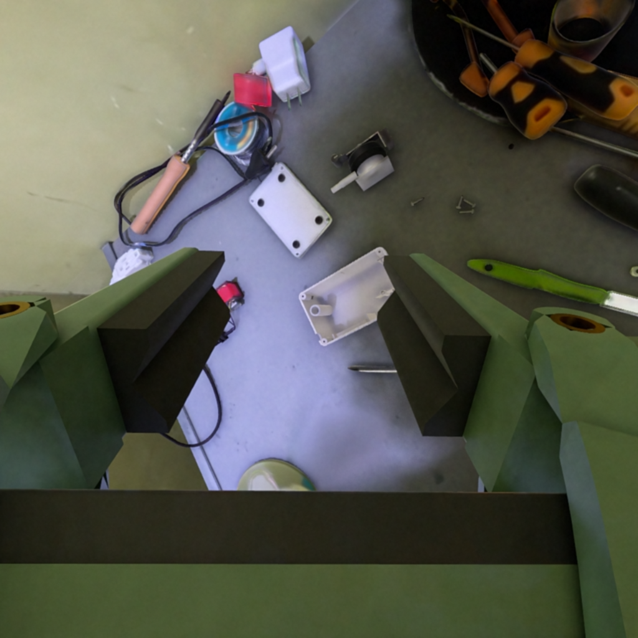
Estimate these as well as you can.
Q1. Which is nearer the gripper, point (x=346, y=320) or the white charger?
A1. Point (x=346, y=320)

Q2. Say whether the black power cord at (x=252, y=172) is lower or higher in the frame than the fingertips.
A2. Higher

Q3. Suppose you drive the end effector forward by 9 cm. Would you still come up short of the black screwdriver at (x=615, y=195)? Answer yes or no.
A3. Yes

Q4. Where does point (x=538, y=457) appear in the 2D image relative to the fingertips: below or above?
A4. Below

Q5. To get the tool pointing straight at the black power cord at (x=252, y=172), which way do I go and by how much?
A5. Left by 6.4 cm; up by 2.4 cm

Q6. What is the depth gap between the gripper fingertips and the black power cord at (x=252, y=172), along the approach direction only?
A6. 30.1 cm

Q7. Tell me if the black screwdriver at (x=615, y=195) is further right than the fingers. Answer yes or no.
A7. Yes

